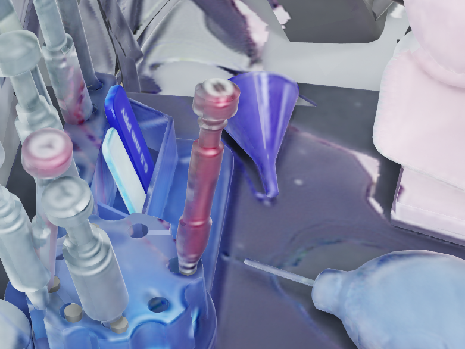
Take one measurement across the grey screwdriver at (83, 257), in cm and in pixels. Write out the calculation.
True size ≈ 1.8 cm
Opposite edges: (66, 264), (112, 246)
Apparent size = √((112 - 66)² + (264 - 246)²) = 49 px
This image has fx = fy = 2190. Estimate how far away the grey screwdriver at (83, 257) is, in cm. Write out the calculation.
Depth = focal length × true size / apparent size = 2190 × 1.8 / 49 = 80.4 cm
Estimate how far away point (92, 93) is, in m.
0.92
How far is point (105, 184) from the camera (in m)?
0.91
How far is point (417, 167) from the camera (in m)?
0.89
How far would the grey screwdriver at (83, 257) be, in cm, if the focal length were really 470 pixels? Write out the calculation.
Depth = focal length × true size / apparent size = 470 × 1.8 / 49 = 17.3 cm
